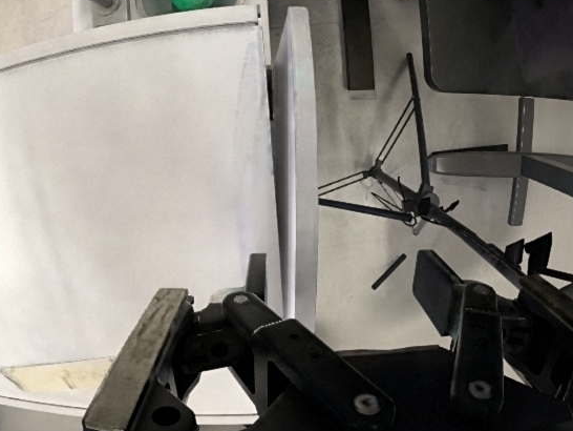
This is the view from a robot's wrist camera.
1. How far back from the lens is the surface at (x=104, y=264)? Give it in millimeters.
206 mm
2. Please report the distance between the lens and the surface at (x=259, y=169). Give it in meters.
0.195 m
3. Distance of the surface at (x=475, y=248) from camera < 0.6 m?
Yes
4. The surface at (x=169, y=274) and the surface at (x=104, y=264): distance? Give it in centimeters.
4.0 cm
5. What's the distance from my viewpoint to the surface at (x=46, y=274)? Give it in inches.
8.1 in
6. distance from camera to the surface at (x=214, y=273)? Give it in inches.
8.3 in
